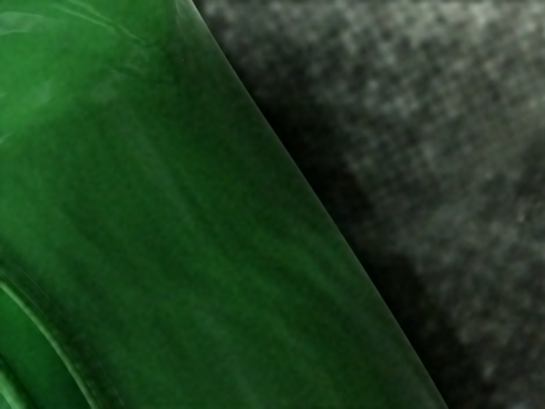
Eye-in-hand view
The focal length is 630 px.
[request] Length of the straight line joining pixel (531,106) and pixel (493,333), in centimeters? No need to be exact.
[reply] Approx. 2 centimeters
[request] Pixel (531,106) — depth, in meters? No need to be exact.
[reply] Approx. 0.05 meters
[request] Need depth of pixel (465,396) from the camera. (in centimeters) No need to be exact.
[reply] Approx. 6 centimeters
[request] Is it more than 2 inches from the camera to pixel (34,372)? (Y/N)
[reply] N
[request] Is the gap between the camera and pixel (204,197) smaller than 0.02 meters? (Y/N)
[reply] N
